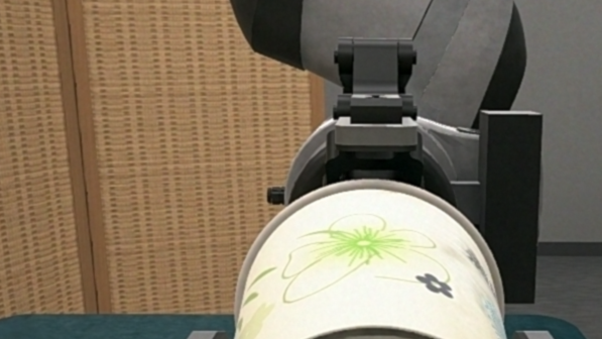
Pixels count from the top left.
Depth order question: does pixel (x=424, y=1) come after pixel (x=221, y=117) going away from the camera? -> no
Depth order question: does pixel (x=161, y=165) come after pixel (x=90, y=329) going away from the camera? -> yes
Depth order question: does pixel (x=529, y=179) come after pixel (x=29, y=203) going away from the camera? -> no
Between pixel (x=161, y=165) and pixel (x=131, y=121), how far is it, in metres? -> 0.11 m
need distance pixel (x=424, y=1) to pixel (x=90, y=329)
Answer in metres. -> 0.62 m
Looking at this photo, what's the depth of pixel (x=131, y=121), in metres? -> 1.47 m
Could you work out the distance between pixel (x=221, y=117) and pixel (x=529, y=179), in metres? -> 1.23 m
